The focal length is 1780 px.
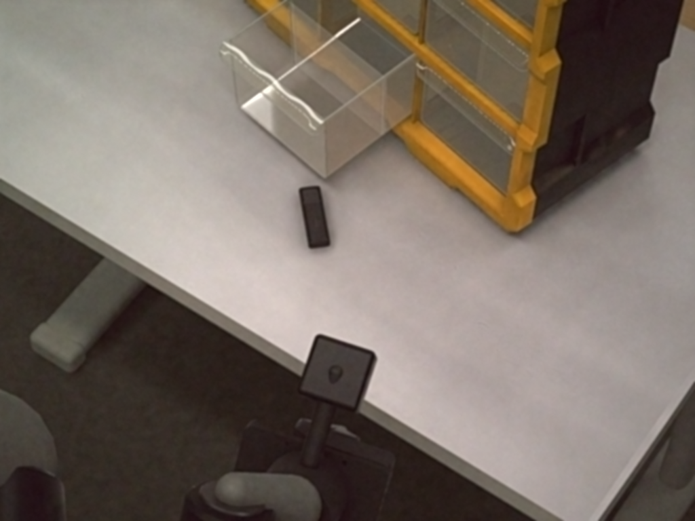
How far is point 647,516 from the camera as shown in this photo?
1.977 meters

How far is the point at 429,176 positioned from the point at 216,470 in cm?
68.9

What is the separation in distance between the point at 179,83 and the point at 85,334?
65.4 cm

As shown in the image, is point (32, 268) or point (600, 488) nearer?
point (600, 488)

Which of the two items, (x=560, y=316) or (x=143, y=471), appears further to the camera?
(x=143, y=471)

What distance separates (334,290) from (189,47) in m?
0.289

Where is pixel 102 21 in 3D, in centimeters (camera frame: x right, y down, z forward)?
(-21.6, -21.1, 157.1)

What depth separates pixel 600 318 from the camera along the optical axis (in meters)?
1.394

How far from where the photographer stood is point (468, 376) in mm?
1358

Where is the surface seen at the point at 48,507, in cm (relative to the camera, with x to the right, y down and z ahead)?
(-14.7, 12.1, 87.2)

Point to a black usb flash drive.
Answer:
(316,228)

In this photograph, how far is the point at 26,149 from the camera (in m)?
1.480

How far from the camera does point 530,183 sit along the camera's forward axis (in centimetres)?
140.0

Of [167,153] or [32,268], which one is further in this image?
[32,268]

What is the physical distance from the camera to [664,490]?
1.998 metres

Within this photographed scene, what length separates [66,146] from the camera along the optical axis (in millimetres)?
1483

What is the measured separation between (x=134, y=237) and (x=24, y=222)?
2.854 ft

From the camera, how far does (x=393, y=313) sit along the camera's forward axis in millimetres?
1392
